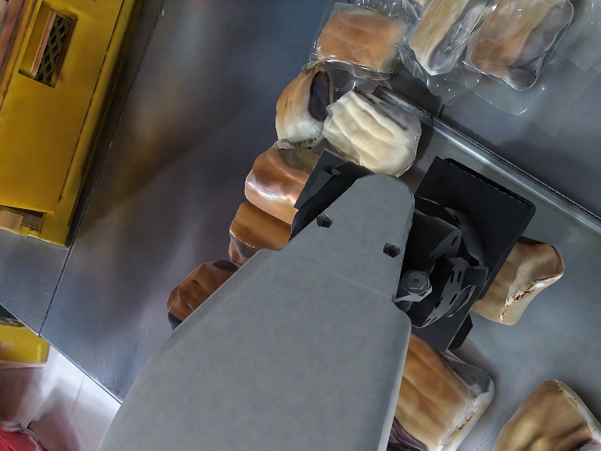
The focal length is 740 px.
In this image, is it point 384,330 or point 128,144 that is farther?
point 128,144

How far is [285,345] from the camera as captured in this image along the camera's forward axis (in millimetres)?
272

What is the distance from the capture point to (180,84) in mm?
1069

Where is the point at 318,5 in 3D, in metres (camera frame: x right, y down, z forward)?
(0.021, -0.266, 0.901)

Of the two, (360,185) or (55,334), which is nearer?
(360,185)

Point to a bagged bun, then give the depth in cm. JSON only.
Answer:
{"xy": [426, 62], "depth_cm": 69.0}

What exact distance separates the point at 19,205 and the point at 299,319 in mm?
924

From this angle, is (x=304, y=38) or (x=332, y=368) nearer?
(x=332, y=368)

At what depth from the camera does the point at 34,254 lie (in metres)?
1.243

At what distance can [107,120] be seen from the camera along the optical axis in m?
1.190

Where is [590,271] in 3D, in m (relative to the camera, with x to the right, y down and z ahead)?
(0.227, 0.036, 0.579)

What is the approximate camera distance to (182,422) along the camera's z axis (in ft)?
0.844

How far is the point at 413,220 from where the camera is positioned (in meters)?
0.321

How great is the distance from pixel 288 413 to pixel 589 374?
1.239 feet

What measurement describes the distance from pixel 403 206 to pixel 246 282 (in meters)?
0.072

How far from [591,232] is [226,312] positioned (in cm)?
40.2

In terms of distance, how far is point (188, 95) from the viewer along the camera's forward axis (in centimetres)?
104.6

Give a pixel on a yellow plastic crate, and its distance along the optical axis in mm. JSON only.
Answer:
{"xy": [35, 144], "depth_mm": 1106}

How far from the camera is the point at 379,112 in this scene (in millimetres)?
703
